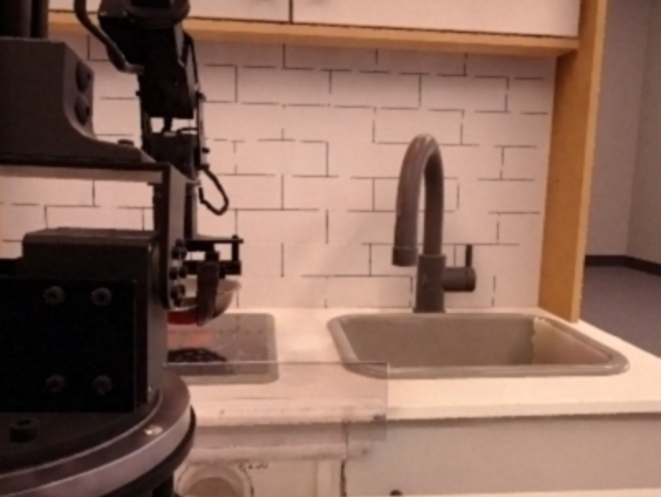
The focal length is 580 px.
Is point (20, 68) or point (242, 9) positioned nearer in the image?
point (20, 68)

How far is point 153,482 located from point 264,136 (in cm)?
51.0

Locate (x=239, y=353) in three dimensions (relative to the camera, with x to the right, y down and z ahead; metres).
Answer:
(-0.075, 0.086, 0.477)

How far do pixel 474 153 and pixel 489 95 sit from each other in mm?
65

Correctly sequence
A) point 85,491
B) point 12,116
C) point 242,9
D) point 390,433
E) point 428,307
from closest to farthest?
1. point 85,491
2. point 12,116
3. point 390,433
4. point 242,9
5. point 428,307

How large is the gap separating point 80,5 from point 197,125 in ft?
0.40

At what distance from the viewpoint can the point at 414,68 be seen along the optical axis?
0.64 meters

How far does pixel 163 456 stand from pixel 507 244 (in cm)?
57.8

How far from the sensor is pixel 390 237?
65.8 cm

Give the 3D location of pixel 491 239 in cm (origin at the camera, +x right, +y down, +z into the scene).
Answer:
(18.5, -1.0, 67.1)

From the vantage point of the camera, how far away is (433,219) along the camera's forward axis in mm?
623

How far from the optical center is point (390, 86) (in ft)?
2.08

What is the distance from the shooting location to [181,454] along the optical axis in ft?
0.54

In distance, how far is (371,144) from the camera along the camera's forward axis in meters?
0.64

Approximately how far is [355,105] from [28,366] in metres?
0.53

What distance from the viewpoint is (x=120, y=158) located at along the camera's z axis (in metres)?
0.16

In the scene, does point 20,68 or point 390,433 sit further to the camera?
point 390,433

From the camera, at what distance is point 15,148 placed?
6.13 inches

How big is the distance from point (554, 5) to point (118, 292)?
586 mm

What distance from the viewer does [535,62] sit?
2.130 ft

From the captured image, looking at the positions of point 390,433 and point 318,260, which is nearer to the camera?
point 390,433

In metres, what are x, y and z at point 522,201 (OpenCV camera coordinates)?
(0.221, -0.054, 0.669)

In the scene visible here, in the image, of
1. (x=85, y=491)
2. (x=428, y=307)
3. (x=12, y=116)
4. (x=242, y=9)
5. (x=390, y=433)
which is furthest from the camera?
(x=428, y=307)
